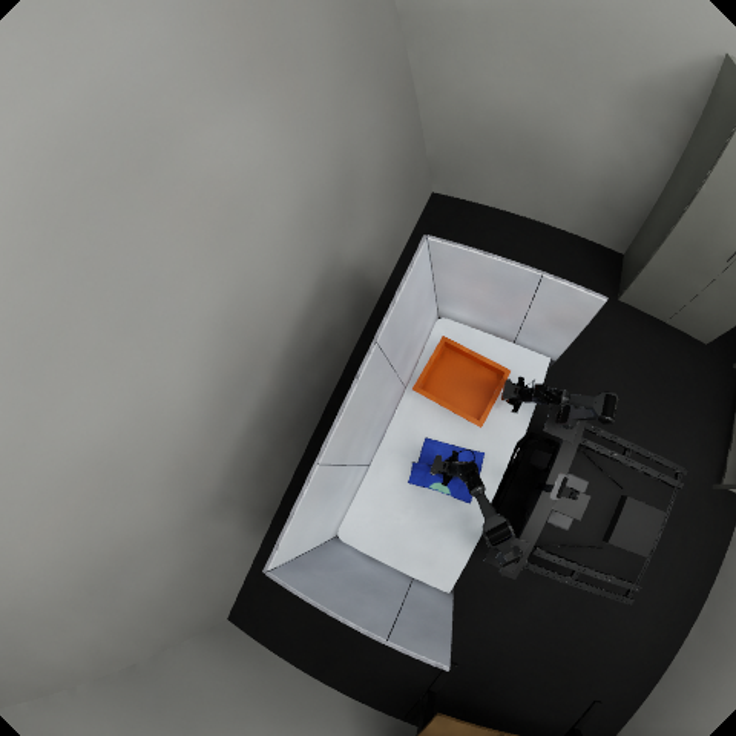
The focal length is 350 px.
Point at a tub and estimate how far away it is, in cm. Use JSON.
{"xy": [456, 388], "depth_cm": 155.1}
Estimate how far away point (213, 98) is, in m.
0.777
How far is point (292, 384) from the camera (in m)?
1.923
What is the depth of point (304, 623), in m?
2.045
